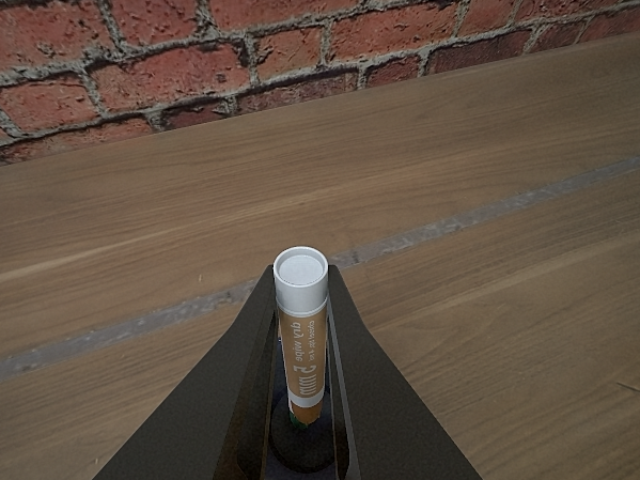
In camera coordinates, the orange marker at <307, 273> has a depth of 106 millimetres.
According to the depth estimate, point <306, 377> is 139 millimetres from the camera.
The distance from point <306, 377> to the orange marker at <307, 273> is 57 millimetres.
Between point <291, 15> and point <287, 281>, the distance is 404 millimetres.
